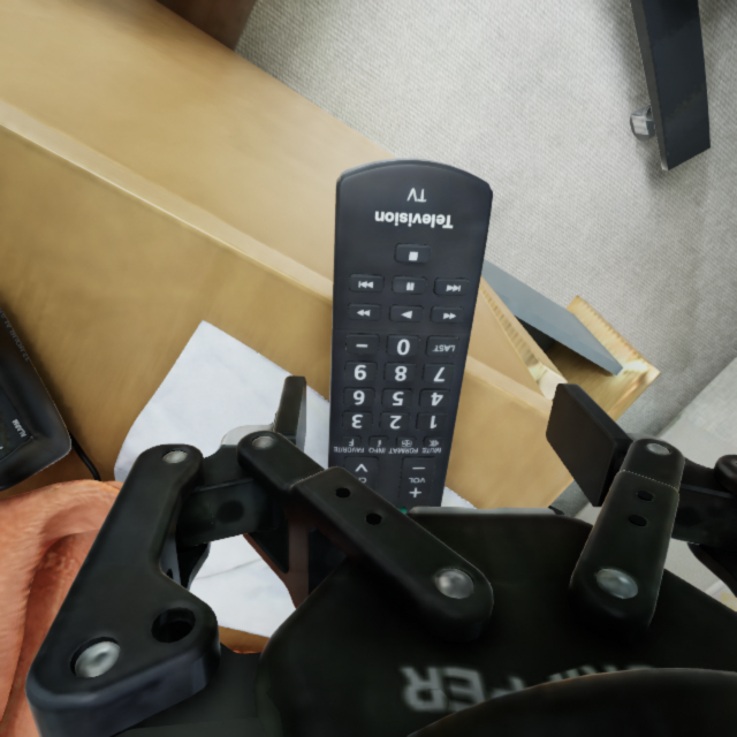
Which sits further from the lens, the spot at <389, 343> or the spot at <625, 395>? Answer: The spot at <625, 395> is farther.
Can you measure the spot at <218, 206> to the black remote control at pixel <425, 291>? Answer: approx 10.0 cm
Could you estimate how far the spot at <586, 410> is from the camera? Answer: Close to 14.6 cm.
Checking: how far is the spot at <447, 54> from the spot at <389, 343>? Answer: About 82.2 cm, straight-line.
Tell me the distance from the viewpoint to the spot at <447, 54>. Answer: Close to 81.6 cm.
